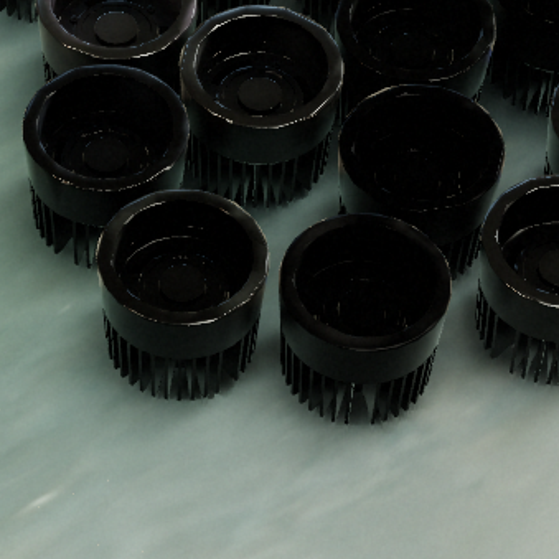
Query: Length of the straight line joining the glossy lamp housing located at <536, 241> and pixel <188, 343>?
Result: 13.3cm
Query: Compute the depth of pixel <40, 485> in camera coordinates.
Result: 94.8cm
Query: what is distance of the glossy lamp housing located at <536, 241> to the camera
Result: 98.1cm
